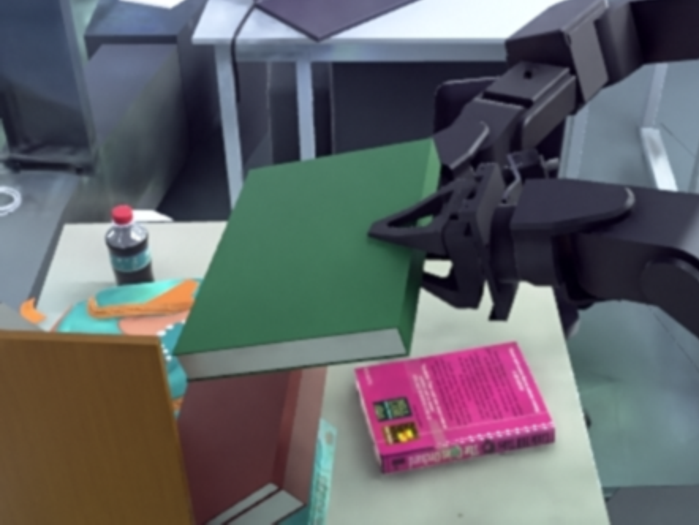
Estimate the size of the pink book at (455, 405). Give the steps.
Actual size ≈ 24.2 cm
Edge pixels: (365, 422), (539, 390)
Size in pixels = √((539 - 365)² + (422 - 390)²) = 177 px
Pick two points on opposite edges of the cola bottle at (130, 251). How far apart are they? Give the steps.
Actual size ≈ 5.9 cm
Edge pixels: (109, 255), (149, 249)
Size in pixels = √((149 - 109)² + (255 - 249)²) = 40 px
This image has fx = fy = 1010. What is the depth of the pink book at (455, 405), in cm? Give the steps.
Distance = focal length · actual size / size in pixels = 1010 · 24.2 / 177 = 138.1 cm
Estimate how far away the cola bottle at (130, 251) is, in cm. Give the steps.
Distance = focal length · actual size / size in pixels = 1010 · 5.9 / 40 = 149.0 cm
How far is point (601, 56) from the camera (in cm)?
123.1
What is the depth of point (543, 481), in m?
1.301
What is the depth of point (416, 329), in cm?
151.5
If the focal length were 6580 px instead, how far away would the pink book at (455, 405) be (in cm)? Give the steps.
Distance = focal length · actual size / size in pixels = 6580 · 24.2 / 177 = 899.6 cm
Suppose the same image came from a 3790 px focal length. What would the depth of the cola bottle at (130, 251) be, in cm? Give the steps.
Distance = focal length · actual size / size in pixels = 3790 · 5.9 / 40 = 559.0 cm
